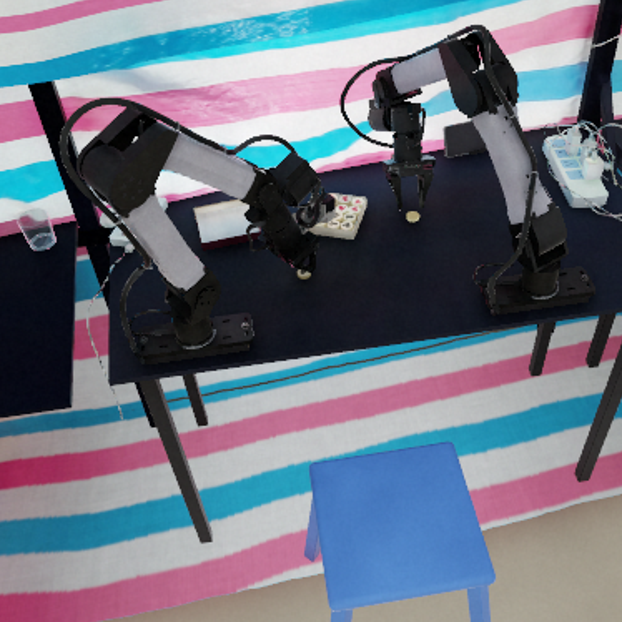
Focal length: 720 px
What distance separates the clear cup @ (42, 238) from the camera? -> Approx. 1.49 m.
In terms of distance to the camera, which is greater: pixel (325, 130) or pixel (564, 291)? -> Pixel (325, 130).
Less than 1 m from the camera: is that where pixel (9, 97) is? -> No.
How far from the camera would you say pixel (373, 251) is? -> Approx. 1.43 m.
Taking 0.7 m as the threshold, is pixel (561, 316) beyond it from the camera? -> Yes.
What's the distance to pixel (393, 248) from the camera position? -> Approx. 1.44 m.
